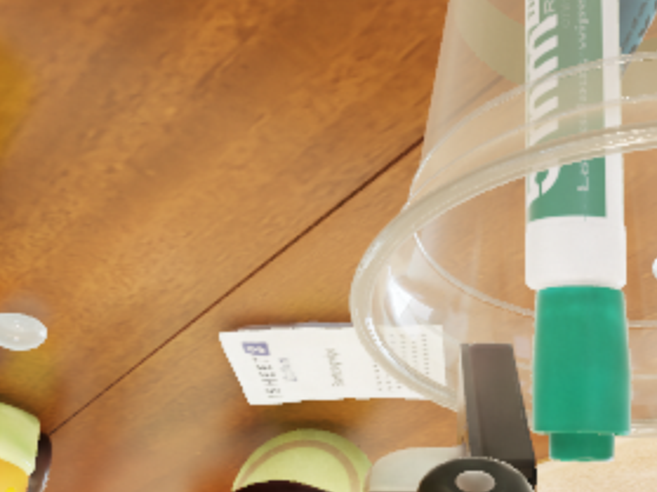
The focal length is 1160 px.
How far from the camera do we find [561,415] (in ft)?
0.62

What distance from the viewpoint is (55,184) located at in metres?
0.35

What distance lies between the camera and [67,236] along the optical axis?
37.6cm

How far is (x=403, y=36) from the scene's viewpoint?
28.3 cm

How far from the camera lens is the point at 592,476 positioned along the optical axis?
1.725ft

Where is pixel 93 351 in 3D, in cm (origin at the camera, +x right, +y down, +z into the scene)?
(-8.7, 3.9, 44.9)

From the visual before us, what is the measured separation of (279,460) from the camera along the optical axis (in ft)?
1.57

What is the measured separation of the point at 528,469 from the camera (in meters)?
0.13

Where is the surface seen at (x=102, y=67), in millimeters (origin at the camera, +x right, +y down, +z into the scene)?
(-58, -46, 301)

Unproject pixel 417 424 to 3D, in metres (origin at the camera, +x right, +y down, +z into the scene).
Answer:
(0.039, 0.076, 0.499)

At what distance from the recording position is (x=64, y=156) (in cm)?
33.7

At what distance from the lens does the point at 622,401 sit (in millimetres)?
190

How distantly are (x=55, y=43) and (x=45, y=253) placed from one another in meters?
0.11
